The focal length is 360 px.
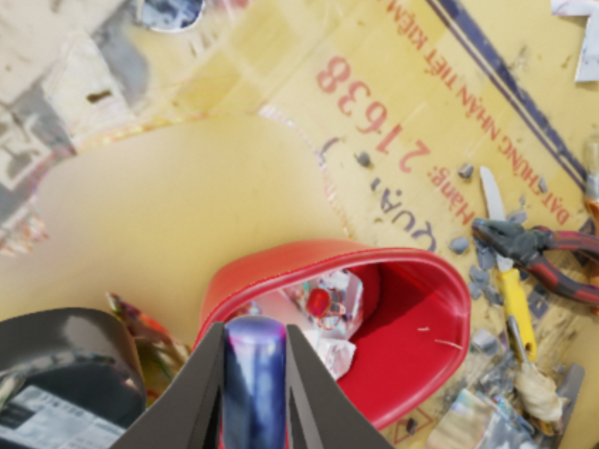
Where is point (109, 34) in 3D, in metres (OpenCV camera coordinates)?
(-0.143, -0.143, 0.224)

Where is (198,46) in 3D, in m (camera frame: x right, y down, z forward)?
(-0.081, -0.140, 0.247)

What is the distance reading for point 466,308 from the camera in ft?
0.942

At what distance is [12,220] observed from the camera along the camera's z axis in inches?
8.76

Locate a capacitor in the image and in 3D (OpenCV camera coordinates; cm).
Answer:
[266,429], at (-1.1, 5.2, 10.1)

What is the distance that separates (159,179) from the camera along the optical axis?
0.253m

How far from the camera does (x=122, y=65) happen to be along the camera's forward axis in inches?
9.06

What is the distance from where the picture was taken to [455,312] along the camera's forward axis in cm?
29.2

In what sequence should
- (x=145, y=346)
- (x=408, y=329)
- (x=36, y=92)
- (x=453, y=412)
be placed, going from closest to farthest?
(x=36, y=92) → (x=145, y=346) → (x=408, y=329) → (x=453, y=412)

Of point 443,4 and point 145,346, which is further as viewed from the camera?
point 443,4

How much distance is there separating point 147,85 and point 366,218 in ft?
0.729

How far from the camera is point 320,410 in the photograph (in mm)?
68

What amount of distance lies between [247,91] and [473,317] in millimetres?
317

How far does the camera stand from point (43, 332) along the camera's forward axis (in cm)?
19.3

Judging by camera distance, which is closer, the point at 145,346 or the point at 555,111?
the point at 145,346

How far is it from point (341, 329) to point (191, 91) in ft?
0.748

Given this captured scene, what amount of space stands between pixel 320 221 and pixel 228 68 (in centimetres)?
15.2

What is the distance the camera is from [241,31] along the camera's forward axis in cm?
25.8
